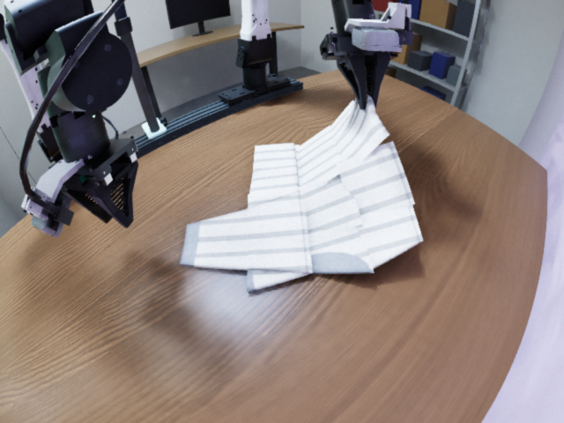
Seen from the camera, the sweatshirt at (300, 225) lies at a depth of 12.8 inches.
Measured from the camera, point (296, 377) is 8.6 inches away.
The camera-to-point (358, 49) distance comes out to 9.5 inches.
